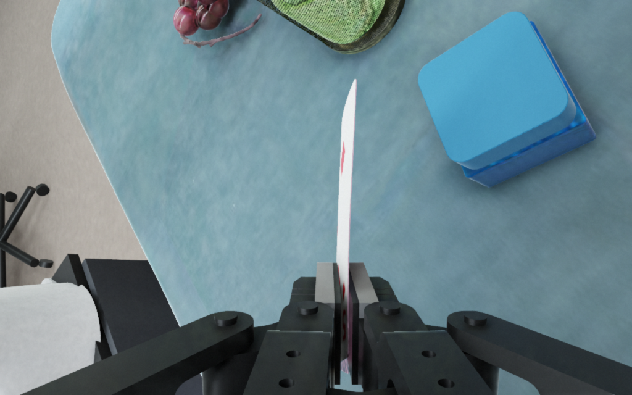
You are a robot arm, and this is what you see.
Straight-line distance, gripper fingertips to the mesh container at (x=355, y=47)?
Answer: 25.7 cm.
Is the fingertip distance to the blue block at (x=498, y=71) shorter than 20 cm? Answer yes or no.
Answer: Yes.
